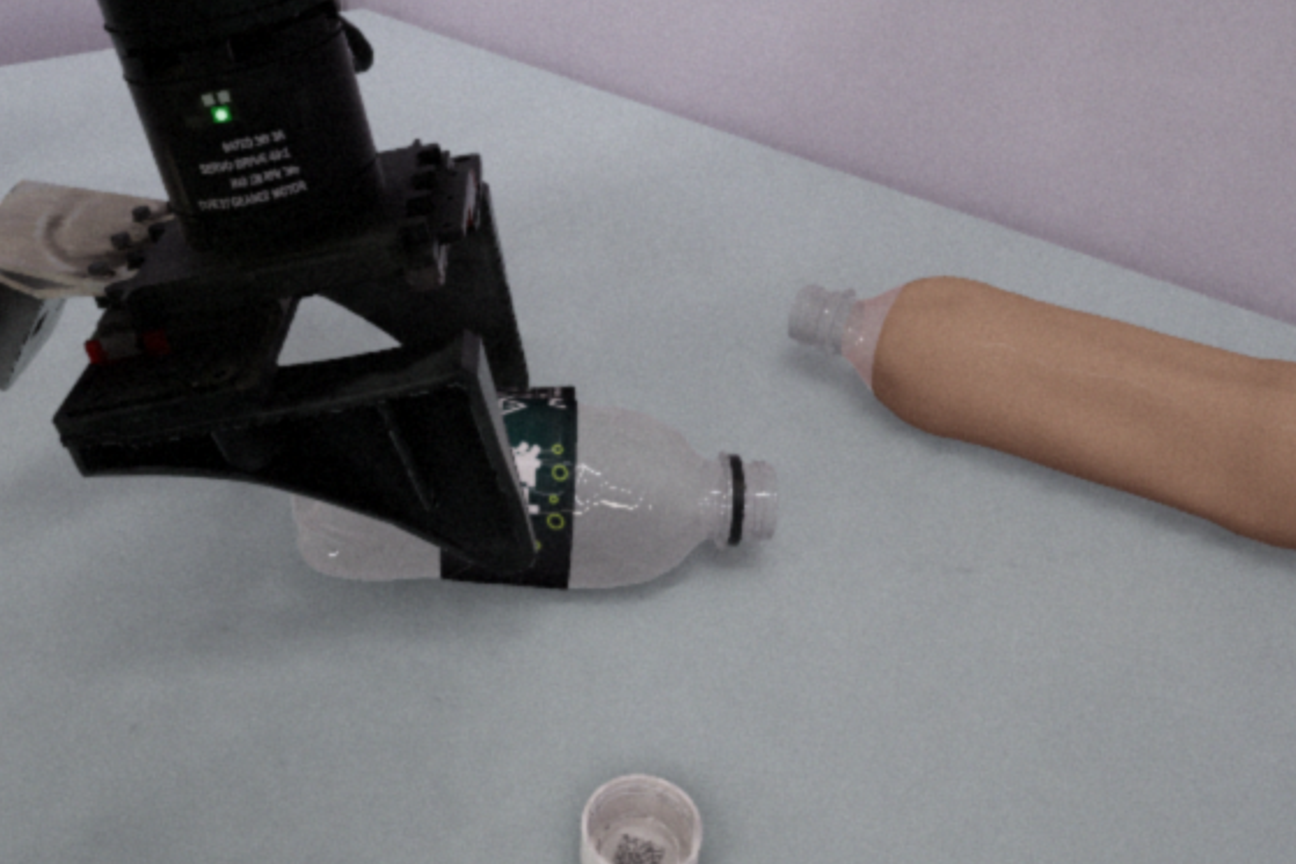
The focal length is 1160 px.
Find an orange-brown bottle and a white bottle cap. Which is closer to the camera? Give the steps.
Orange-brown bottle: at (958, 376), depth ≈ 44.7 cm
White bottle cap: at (636, 818), depth ≈ 30.1 cm
Compare the depths: 30.1 < 44.7
Answer: white bottle cap
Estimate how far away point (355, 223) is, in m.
0.309
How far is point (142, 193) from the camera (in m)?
0.641
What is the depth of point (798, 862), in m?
0.297
